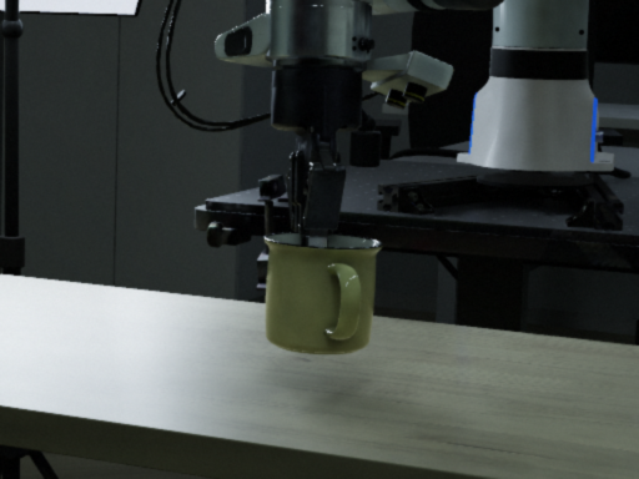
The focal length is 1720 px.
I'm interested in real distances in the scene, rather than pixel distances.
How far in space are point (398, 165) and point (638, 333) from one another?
69.0 cm

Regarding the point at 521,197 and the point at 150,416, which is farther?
the point at 521,197

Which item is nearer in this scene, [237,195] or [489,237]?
[489,237]

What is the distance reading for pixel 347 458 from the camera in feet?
3.87

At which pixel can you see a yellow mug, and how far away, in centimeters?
(327,299), 134.3 centimeters

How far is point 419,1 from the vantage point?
1440mm

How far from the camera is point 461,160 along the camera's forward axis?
2059 mm

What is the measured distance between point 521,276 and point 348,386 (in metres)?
0.60

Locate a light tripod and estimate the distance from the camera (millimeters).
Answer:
[10,247], 2195 millimeters

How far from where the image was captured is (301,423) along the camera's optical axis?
1.27 meters

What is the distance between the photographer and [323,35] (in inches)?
54.36

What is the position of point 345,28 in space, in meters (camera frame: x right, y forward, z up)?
(0.021, 1.386, 0.170)

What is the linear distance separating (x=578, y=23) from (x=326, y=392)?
30.30 inches

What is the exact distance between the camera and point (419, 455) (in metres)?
1.19

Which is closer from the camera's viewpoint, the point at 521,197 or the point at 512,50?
the point at 512,50

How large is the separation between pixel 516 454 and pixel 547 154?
82.1cm

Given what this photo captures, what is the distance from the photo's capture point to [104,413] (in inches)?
50.18

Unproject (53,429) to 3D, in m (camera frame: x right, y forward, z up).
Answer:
(-0.196, 1.271, -0.140)

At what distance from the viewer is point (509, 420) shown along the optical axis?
4.259ft
